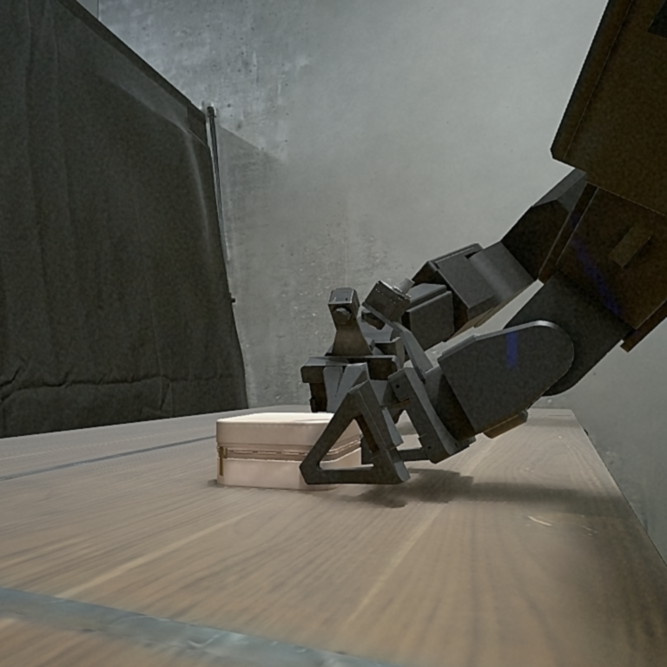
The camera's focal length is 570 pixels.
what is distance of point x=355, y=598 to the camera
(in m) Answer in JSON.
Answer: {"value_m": 0.21}
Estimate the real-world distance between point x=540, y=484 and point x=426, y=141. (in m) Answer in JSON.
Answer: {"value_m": 1.23}
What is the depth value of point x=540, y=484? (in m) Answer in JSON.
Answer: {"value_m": 0.42}
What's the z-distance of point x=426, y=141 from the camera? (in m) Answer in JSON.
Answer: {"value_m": 1.48}
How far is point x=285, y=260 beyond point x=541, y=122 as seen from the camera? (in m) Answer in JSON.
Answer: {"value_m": 0.23}
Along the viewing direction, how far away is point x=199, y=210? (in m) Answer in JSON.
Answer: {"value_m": 1.52}
